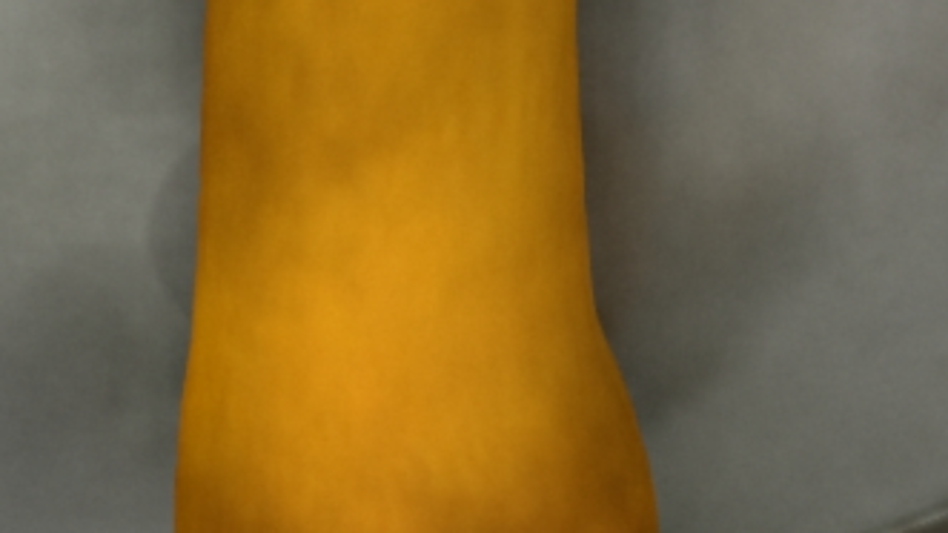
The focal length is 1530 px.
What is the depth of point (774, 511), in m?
0.174
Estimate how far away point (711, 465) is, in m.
0.168
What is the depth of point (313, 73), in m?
0.094
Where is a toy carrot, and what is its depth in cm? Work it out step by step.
Position in the image: (388, 365)
Endpoints: (195, 283), (592, 283)
Size in pixels = 592 - 195 = 397 px
Physical size ~ 2.9 cm
Depth = focal length * physical size / size in pixels = 1530 * 2.9 / 397 = 11.2 cm
